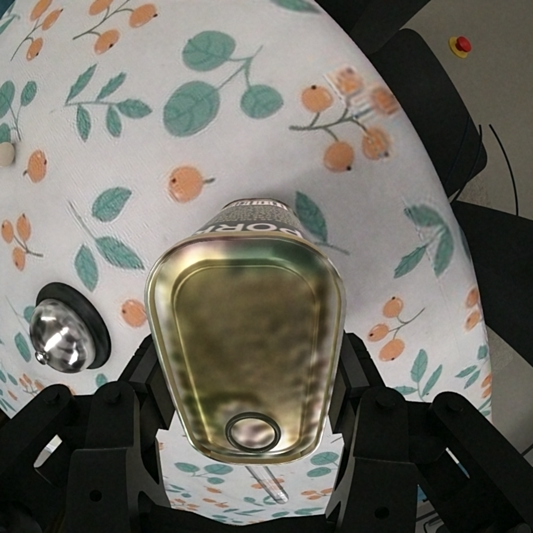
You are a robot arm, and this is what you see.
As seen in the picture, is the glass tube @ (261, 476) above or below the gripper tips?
below
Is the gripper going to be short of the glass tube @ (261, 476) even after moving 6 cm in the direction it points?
no
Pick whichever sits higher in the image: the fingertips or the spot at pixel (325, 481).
the fingertips
